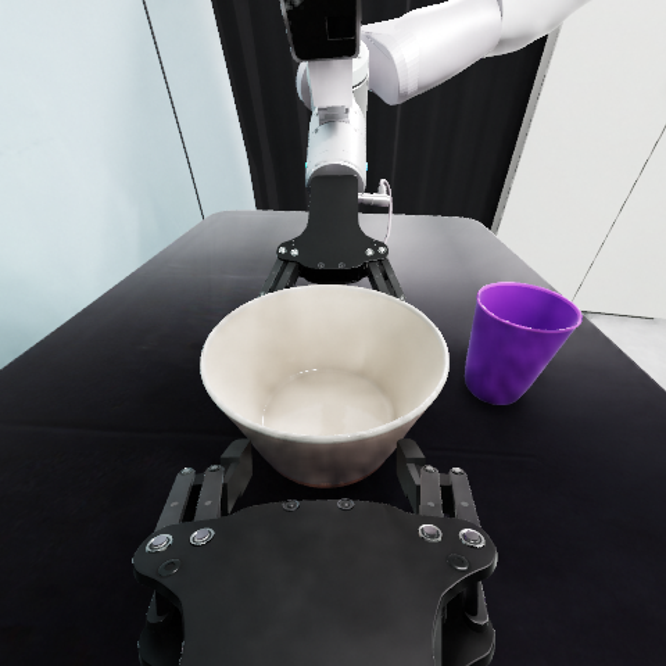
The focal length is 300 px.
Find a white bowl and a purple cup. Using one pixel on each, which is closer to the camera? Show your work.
White bowl: at (310, 390), depth ≈ 22.1 cm
Purple cup: at (512, 347), depth ≈ 19.5 cm
Depths: 19.5 < 22.1
Answer: purple cup
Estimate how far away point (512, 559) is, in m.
0.16
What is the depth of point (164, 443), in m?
0.22
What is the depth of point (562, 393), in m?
0.25
